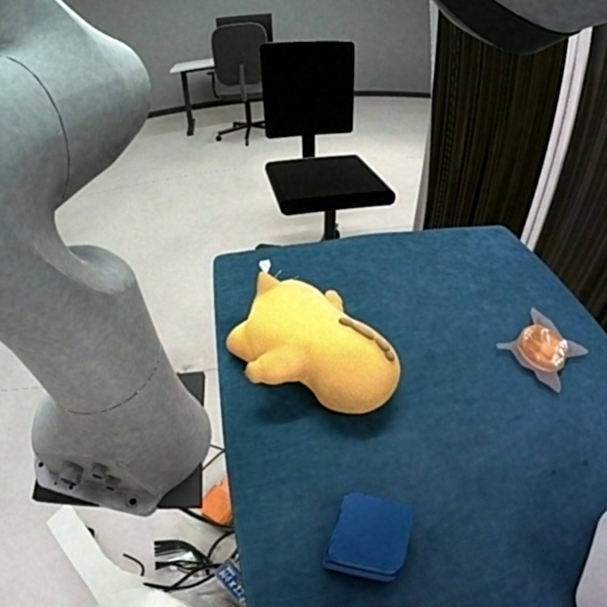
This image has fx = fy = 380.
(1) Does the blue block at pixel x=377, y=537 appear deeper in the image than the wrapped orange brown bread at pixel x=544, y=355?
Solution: no
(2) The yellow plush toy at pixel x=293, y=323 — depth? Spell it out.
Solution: three hundred eighty-eight millimetres
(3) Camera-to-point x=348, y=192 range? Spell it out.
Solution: one thousand three hundred twenty-one millimetres
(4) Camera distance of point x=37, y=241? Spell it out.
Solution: one hundred forty-nine millimetres
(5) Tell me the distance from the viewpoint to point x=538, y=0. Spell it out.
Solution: one hundred two millimetres
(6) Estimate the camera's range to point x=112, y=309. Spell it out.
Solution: two hundred nineteen millimetres
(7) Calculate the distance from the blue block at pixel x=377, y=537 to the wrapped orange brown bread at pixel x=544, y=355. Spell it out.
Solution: three hundred thirty-four millimetres
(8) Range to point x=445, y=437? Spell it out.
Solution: three hundred eighty-two millimetres
